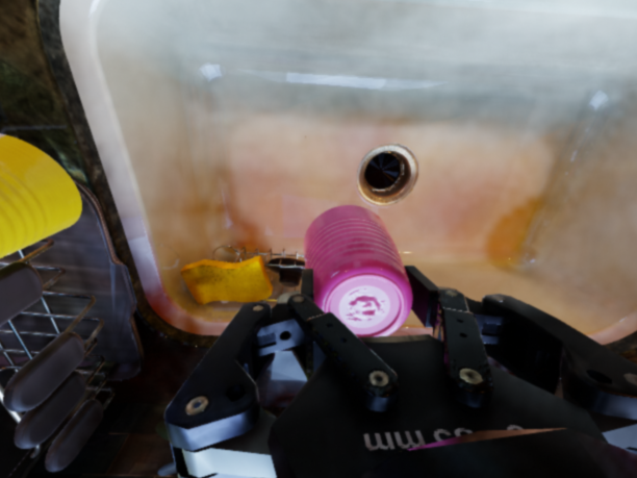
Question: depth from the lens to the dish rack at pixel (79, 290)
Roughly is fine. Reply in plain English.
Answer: The camera sees the dish rack at pixel (79, 290) at a depth of 12 inches.

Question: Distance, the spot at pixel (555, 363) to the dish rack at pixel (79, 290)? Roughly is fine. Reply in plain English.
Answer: distance from the spot at pixel (555, 363) to the dish rack at pixel (79, 290) is roughly 17 inches

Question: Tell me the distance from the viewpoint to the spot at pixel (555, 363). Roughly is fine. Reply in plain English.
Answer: The spot at pixel (555, 363) lies at roughly 4 inches from the camera.

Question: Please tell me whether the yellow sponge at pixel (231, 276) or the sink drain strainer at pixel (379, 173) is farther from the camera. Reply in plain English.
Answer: Of the yellow sponge at pixel (231, 276) and the sink drain strainer at pixel (379, 173), the one farther from the camera is the sink drain strainer.

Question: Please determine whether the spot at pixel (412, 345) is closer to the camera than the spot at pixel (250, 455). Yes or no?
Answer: No.

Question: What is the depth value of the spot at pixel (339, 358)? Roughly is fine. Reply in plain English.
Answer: The spot at pixel (339, 358) has a depth from the camera of 3 inches.

